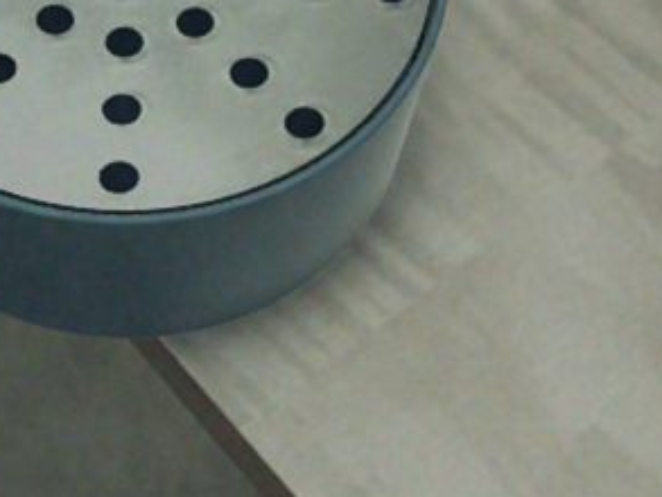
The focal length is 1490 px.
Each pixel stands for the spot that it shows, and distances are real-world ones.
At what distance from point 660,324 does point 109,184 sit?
11.3cm

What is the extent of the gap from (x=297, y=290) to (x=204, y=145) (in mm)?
52

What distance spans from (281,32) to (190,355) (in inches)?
2.57

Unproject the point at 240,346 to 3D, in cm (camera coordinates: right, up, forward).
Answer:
(-1.8, -1.9, 28.9)

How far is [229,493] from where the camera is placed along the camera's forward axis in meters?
1.03

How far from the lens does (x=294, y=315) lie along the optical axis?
0.964ft

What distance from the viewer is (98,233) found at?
245 mm

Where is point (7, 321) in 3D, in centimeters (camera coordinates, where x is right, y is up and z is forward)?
(-23.6, -5.4, 107.5)

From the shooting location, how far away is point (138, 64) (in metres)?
0.26

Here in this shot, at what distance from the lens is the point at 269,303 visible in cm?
29.1

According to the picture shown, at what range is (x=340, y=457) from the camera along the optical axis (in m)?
0.28

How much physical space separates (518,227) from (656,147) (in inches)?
1.43

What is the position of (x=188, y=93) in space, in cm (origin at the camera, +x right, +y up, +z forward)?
(-2.5, 2.7, 25.9)

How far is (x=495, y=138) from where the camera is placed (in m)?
0.32

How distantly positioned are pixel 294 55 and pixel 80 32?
39 mm

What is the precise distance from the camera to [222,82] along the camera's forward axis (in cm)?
26.1

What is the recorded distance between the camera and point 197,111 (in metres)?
0.26

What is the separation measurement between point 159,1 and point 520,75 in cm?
9.1
